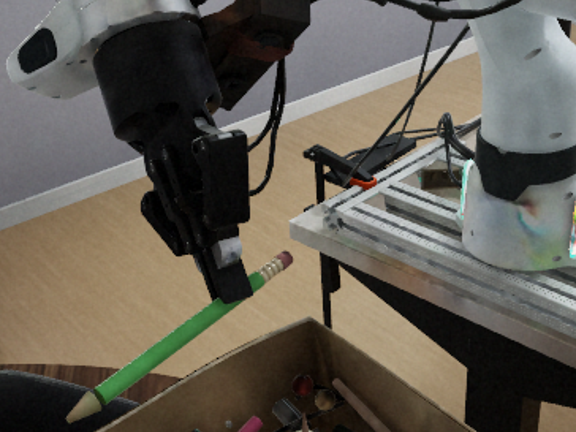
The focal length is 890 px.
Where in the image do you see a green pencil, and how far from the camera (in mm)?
(132, 367), 512 mm

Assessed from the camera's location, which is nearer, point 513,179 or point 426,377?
point 513,179

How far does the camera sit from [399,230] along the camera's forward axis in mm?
1127

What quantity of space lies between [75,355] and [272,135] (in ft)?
5.372

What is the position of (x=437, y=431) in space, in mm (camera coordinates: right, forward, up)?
(83, 496, -120)

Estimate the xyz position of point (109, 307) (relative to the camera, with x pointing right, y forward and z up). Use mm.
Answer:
(-484, 2384, -250)

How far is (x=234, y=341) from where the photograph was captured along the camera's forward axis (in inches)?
87.74

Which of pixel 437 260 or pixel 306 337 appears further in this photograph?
pixel 437 260

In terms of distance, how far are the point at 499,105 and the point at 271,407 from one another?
0.511 m

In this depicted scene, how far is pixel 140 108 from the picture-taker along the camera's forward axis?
1.795 ft

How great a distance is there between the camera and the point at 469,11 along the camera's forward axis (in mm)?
566

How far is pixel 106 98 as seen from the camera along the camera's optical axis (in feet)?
1.859

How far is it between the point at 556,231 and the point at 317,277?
1.482 m

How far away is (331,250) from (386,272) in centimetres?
9.6

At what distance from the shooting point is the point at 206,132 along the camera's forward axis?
1.749 ft

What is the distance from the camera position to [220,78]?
0.643 meters

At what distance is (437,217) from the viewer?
1.157 m
